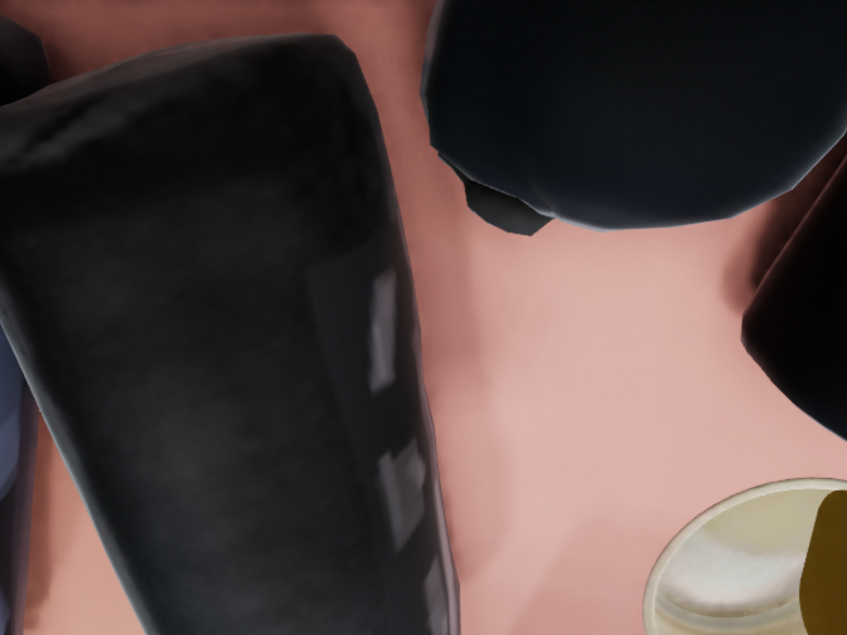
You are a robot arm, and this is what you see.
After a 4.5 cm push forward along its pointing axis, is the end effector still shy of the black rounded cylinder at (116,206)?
Yes.
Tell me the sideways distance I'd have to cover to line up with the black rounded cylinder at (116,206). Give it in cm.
4.2 cm left.
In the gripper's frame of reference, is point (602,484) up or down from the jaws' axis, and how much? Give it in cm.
5.8 cm down.
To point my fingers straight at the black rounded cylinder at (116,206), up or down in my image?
Up.
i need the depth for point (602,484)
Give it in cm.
20.1 cm.
